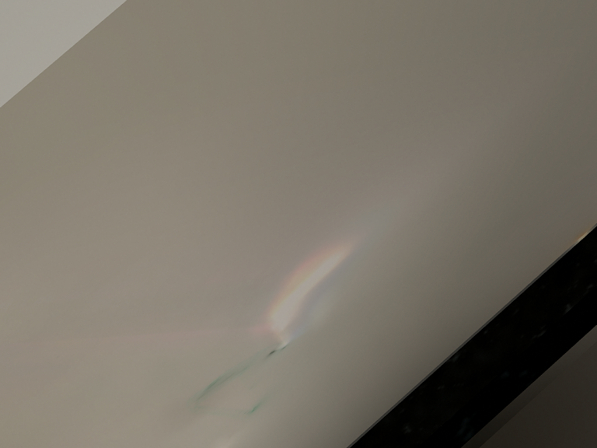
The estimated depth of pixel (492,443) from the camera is 2.60 m.
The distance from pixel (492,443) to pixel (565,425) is 0.10 m.
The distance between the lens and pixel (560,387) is 2.61 m.
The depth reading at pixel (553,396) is 2.61 m.
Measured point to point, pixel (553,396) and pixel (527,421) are 0.04 m apart.
